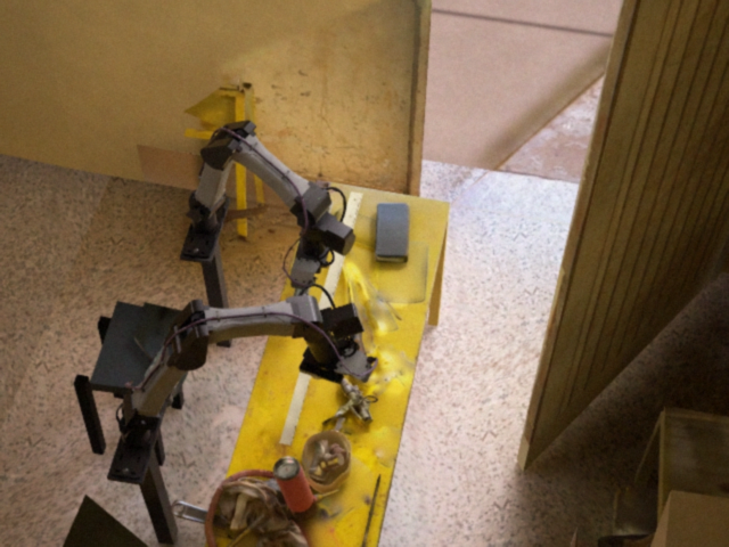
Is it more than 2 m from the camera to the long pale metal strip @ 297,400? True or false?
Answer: true
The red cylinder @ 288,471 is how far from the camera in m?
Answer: about 2.48 m
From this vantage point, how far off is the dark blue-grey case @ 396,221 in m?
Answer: about 3.05 m
